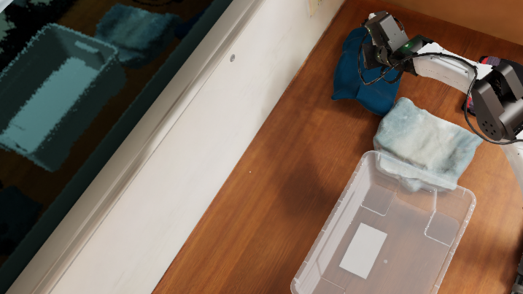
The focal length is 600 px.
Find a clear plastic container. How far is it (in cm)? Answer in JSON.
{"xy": [390, 241], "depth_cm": 141.6}
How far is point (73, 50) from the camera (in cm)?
99.6
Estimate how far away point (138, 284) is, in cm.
135.8
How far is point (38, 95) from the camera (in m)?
0.963
